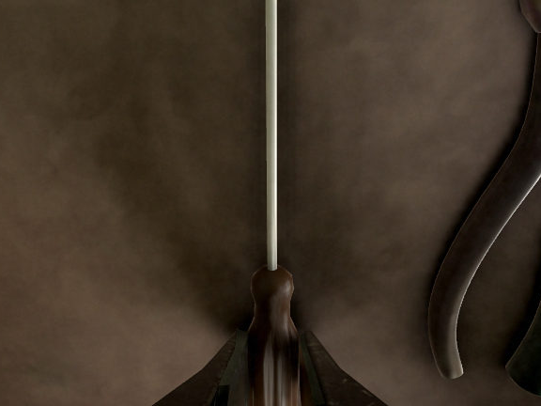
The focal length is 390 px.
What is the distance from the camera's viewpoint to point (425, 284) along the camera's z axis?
0.139 m

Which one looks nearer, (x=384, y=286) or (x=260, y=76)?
(x=260, y=76)

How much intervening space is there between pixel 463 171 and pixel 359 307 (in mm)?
59

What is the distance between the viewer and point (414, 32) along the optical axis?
112mm

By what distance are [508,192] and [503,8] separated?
0.170ft

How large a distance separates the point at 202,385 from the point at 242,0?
10.0 centimetres

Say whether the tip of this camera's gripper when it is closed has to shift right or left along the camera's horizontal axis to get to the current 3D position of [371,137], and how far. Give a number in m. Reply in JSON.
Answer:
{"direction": "right", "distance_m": 0.031}

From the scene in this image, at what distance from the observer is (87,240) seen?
0.134m

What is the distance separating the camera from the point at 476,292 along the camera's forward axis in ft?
0.459

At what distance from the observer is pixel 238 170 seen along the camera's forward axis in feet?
0.412

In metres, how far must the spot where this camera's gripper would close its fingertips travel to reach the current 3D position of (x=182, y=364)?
0.041

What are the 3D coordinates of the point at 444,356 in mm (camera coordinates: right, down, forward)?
(61, 54, 138)

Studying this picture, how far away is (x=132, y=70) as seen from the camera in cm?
11.6

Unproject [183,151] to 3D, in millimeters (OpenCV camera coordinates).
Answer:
(-27, -16, 124)

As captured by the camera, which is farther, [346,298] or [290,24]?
[346,298]

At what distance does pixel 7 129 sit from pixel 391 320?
0.143m

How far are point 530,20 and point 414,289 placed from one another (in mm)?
89

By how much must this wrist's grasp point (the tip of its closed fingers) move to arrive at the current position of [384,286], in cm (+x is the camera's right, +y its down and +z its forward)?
(4.0, -1.4, 0.2)

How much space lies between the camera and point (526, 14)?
106 millimetres

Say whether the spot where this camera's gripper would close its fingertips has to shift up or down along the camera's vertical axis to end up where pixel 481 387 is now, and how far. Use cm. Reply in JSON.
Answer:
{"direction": "down", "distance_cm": 2.9}

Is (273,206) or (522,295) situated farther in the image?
(522,295)

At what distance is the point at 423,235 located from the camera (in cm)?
13.3

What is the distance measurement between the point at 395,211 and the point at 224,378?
0.074 metres

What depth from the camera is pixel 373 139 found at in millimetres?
122

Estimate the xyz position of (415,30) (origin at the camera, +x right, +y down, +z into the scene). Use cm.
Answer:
(4.1, -4.9, 11.1)
